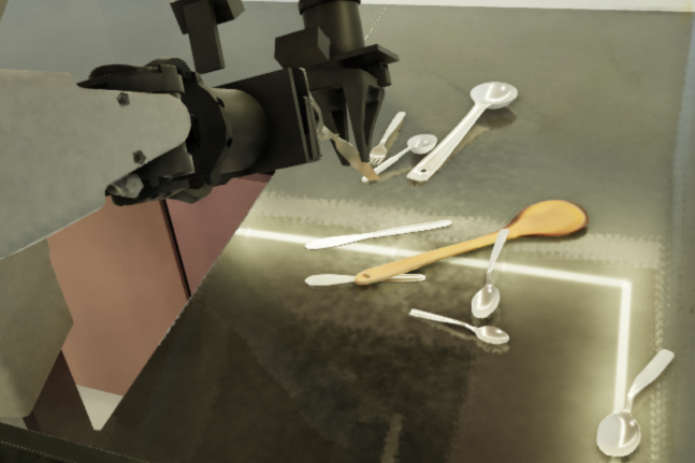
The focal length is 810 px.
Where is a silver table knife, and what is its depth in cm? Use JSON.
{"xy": [416, 228], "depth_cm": 103.9}
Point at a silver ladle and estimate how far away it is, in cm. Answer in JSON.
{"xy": [492, 100], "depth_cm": 127.6}
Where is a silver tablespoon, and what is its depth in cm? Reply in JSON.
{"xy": [610, 437], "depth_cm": 74.6}
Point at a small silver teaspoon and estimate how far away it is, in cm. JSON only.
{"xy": [490, 331], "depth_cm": 87.5}
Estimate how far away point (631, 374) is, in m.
0.806
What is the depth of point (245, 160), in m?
0.539
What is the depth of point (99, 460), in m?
0.485
